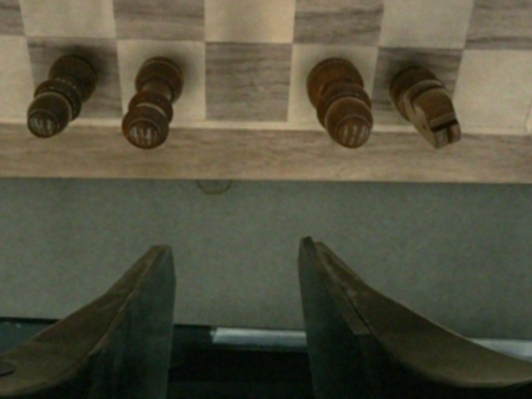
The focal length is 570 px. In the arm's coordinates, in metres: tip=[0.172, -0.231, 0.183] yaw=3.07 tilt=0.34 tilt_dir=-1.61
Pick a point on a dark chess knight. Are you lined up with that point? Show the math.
Dark chess knight: at (413, 93)
Spot straight below the gripper: (235, 104)
Error right in the image ≈ 0.059 m
Error up in the image ≈ 0.012 m
Image right, in the arm's axes = (cos(yaw), sin(yaw)) = (cos(3.07), sin(3.07)) = (-0.997, 0.072)
Image up, in the arm's axes = (-sin(yaw), cos(yaw)) = (-0.072, -0.997)
Move = error right × image right + error up × image up = 0.059 × (-0.997, 0.072) + 0.012 × (-0.072, -0.997) = (-0.060, -0.008) m
New position = tip + move = (0.172, -0.231) + (-0.060, -0.008) = (0.112, -0.239) m
Distance to move = √((-0.060)² + (-0.008)²) = 0.061 m
Lined up (within 0.02 m)? 0.061 ≥ 0.02, so no
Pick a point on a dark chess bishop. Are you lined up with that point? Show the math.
Dark chess bishop: at (43, 112)
Spot straight below the gripper: (235, 104)
Error right in the image ≈ -0.056 m
Error up in the image ≈ 0.016 m
Image right, in the arm's axes = (cos(yaw), sin(yaw)) = (cos(3.07), sin(3.07)) = (-0.997, 0.072)
Image up, in the arm's axes = (-sin(yaw), cos(yaw)) = (-0.072, -0.997)
Move = error right × image right + error up × image up = -0.056 × (-0.997, 0.072) + 0.016 × (-0.072, -0.997) = (0.055, -0.020) m
New position = tip + move = (0.172, -0.231) + (0.055, -0.020) = (0.227, -0.251) m
Distance to move = √(0.055² + (-0.020)²) = 0.059 m
Lined up (within 0.02 m)? 0.059 ≥ 0.02, so no
